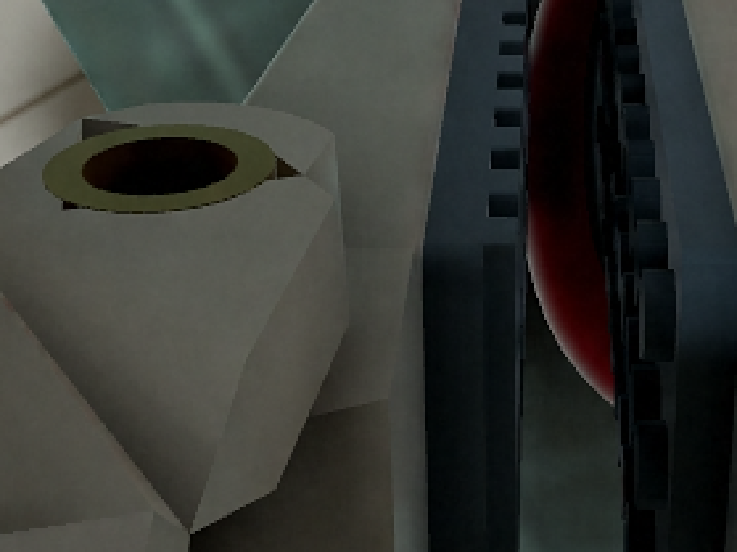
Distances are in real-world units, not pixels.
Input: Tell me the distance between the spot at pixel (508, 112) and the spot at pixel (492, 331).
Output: ~13 mm
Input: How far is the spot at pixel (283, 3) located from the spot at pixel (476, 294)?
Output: ~72 mm
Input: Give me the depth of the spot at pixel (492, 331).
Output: ~55 mm
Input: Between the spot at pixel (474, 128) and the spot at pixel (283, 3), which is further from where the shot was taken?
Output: the spot at pixel (283, 3)
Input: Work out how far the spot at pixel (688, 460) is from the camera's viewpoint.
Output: ~56 mm
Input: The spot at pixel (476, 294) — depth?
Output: ~54 mm
